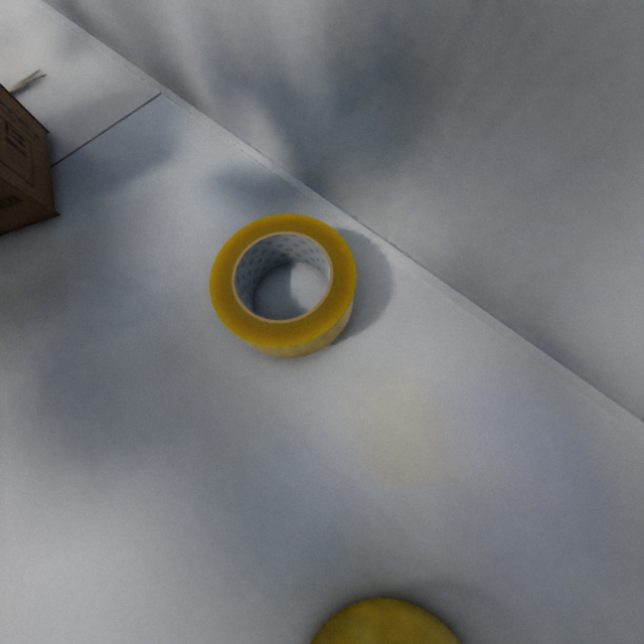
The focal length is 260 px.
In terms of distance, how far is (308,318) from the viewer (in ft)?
0.635

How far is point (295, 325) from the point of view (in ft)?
0.631

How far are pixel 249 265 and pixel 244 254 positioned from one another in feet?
0.051

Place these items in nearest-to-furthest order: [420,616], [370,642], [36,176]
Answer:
[370,642] → [420,616] → [36,176]

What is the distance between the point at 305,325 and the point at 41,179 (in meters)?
0.364

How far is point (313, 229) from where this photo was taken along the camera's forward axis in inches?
8.57

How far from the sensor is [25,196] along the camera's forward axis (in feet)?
0.870

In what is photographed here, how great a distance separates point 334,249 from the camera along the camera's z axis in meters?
0.211

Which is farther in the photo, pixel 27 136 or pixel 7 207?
pixel 27 136

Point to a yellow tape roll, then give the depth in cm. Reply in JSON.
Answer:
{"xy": [275, 337], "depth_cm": 19.0}

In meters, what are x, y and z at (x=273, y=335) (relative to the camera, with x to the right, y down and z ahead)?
(-0.036, 0.010, 0.191)

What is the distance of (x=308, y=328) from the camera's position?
19.1 centimetres

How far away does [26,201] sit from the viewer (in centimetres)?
27.0

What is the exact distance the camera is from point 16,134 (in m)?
0.283

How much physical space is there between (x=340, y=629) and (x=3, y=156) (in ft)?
1.616

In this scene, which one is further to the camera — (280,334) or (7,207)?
(7,207)

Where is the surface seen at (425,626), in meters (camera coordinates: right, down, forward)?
(0.063, 0.186, 0.158)
